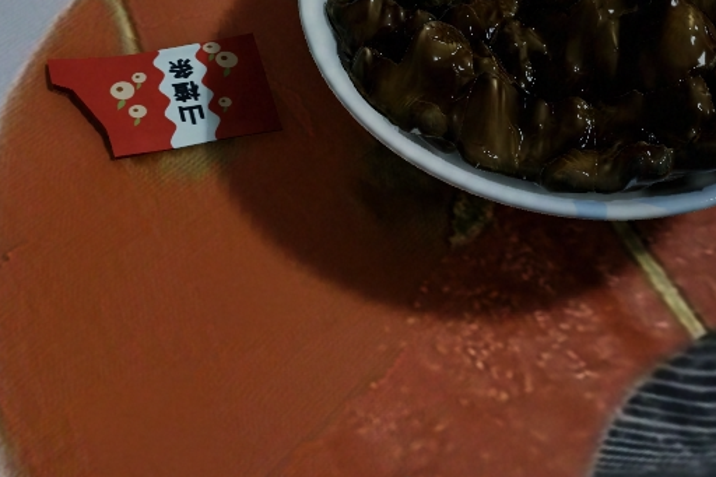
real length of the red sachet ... 68 millimetres
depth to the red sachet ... 413 millimetres
